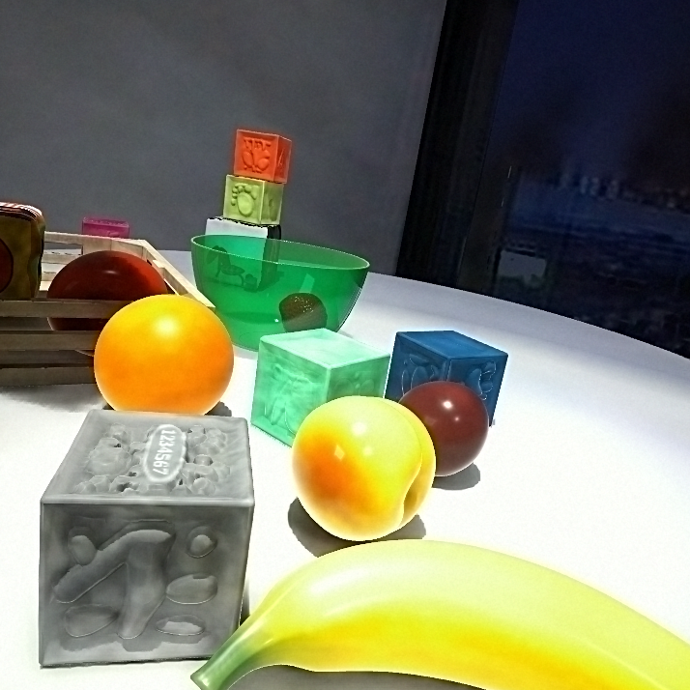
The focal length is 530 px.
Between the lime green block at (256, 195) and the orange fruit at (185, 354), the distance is 44.0 cm.
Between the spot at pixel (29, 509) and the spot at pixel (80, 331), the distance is 13.8 cm.
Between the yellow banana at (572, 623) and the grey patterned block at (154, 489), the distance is 12.1 cm.
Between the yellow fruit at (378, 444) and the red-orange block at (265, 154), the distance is 53.2 cm.
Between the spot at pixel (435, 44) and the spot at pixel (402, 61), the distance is 11.3 cm.
